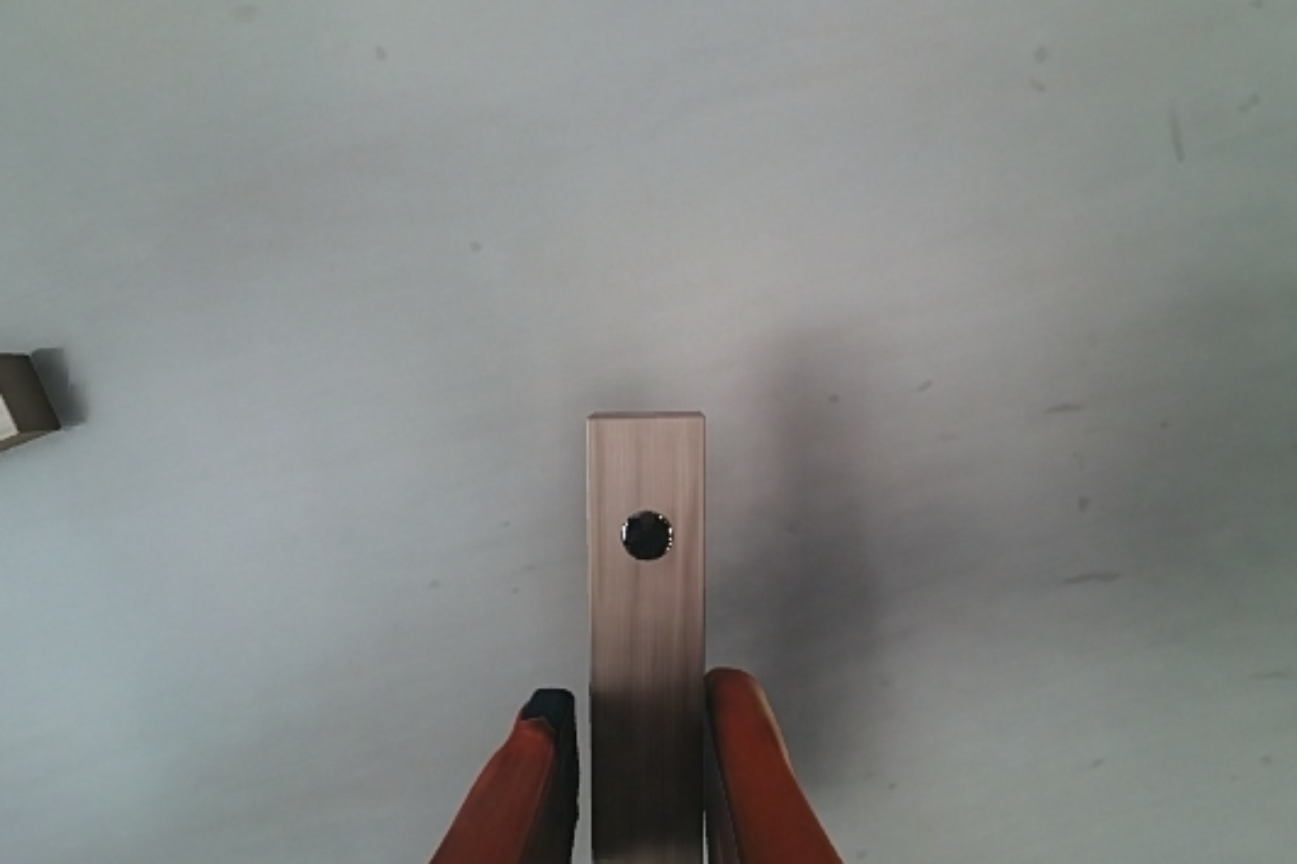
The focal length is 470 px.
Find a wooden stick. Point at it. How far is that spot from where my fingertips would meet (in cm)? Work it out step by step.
Where the fingertips would meet: at (647, 724), depth ≈ 7.7 cm
Wooden stick: at (658, 804), depth ≈ 7.2 cm
Ahead = object depth − fingertip depth = 7.2 − 7.7 = -0.5 cm
Right of the fingertips ≈ 0.2 cm
Down from the fingertips ≈ 0.8 cm
Straight-line distance = √(ahead² + right² + down²) = √((-0.5)² + 0.2² + 0.8²) = 1.0 cm
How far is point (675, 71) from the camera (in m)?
0.104
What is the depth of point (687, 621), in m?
0.070
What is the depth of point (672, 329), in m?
0.107
